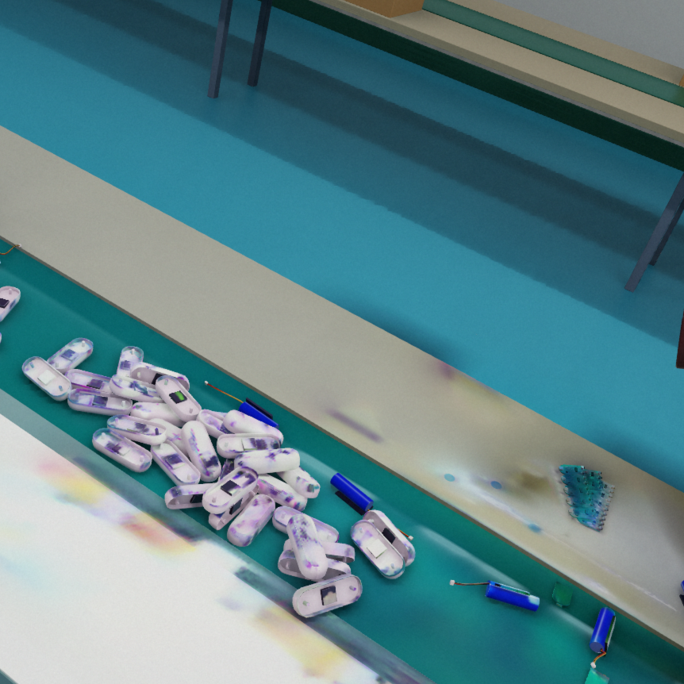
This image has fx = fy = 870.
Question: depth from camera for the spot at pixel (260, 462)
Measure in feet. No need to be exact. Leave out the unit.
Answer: 4

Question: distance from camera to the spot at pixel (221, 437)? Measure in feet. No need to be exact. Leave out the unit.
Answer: 4

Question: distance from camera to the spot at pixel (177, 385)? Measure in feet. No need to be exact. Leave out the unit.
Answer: 4

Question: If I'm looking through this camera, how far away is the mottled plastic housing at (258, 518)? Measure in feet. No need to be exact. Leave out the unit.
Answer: 4

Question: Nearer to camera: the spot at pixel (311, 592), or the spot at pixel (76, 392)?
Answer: spot at pixel (311, 592)

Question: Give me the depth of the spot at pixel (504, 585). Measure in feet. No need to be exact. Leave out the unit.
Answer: 4

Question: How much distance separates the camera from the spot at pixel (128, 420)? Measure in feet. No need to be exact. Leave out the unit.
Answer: 4

